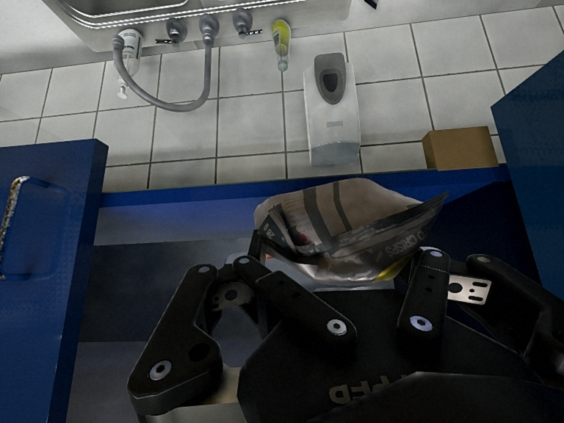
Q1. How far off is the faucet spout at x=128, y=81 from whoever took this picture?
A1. 519 mm

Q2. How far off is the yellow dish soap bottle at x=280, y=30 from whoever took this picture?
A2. 674 mm

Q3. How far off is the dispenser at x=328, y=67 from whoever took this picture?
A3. 576 mm

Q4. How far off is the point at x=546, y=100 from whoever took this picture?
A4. 187 mm

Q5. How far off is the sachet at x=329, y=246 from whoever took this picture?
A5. 135 mm

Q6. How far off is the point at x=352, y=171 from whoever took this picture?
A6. 622 mm

